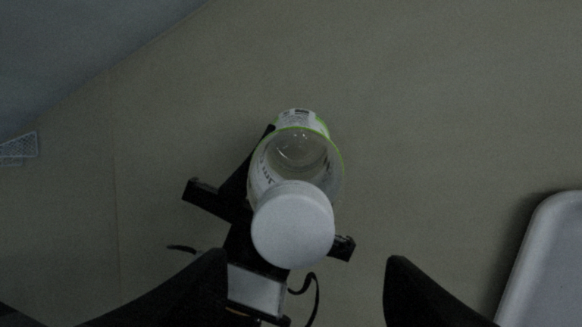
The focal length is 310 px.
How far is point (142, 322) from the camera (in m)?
0.069
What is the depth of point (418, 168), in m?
0.331
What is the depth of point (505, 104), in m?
0.285
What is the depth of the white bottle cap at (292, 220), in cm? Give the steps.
True size: about 4.1 cm
Opposite edges: (292, 183), (292, 269)
Size in pixels = 269 - 183 = 86 px
Distance from the camera = focal length * true size / size in pixels = 310 * 4.1 / 86 = 14.8 cm
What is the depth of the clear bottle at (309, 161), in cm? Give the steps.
True size: about 6.0 cm
Opposite edges: (250, 160), (343, 163)
Size in pixels = sqrt((343 - 250)^2 + (163 - 160)^2) = 93 px
Distance from the camera = focal length * true size / size in pixels = 310 * 6.0 / 93 = 20.0 cm
